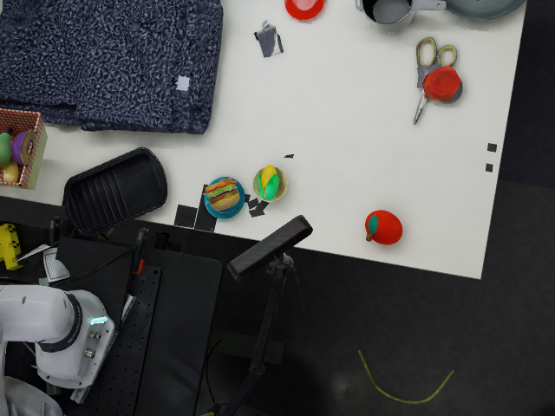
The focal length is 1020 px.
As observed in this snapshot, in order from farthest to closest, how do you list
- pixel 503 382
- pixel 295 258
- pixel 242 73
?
pixel 295 258 → pixel 503 382 → pixel 242 73

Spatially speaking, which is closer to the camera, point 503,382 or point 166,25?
point 166,25

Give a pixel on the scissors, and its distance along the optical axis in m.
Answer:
(428, 69), 2.294 m

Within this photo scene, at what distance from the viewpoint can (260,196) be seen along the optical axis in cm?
232.4

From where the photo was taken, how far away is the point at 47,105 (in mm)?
2481

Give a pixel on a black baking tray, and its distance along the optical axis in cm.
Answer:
(115, 204), 242.7 cm

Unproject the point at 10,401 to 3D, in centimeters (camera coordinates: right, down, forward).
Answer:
(-59.6, 43.3, 228.4)

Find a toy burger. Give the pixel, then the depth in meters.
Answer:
(218, 193), 2.302 meters

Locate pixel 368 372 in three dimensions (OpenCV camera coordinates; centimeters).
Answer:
(26.9, 48.3, 300.7)

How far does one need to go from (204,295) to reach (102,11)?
71.5 centimetres

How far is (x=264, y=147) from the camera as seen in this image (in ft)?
7.764

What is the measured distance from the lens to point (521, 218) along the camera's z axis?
2978mm

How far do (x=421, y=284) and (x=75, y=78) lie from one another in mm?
1193

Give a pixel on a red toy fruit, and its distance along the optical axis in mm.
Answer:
(376, 224), 2213 mm

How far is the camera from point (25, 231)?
245.2cm

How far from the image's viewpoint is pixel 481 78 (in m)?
2.275

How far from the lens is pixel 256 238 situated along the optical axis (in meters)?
2.341

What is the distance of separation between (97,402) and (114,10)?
915 mm

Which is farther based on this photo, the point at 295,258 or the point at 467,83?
the point at 295,258

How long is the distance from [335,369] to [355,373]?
0.063 meters

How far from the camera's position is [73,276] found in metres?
2.355
